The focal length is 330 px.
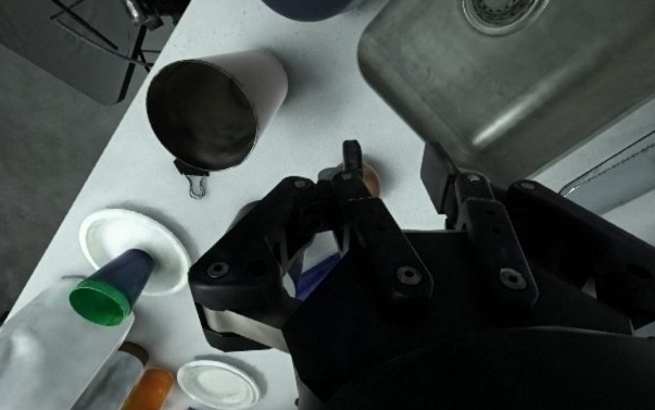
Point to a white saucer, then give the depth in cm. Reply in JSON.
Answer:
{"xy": [237, 389], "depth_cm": 72.9}

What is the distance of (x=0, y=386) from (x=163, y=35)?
3.739ft

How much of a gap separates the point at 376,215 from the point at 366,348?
0.040 m

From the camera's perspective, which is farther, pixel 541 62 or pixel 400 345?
pixel 541 62

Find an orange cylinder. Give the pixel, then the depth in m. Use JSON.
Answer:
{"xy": [155, 394], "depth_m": 0.677}

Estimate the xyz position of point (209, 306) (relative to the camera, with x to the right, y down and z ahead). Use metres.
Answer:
(-0.030, 0.026, 0.086)

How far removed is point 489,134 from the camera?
1.683ft

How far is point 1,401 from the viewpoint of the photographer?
45.0 cm

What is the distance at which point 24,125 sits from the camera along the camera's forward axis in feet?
4.823

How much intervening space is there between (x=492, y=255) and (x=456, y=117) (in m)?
0.482

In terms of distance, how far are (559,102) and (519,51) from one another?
0.306 ft

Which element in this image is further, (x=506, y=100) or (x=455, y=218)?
(x=506, y=100)

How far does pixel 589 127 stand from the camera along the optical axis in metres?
0.383

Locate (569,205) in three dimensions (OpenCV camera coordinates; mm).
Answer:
(84, 0, 112)

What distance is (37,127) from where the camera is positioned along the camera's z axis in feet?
4.816

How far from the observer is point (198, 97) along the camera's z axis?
0.311 meters

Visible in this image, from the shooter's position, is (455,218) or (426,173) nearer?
(455,218)

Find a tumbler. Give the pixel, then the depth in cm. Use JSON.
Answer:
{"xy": [198, 114], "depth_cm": 31.0}

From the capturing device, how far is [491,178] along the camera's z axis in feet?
1.537

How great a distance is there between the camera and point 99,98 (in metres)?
0.440
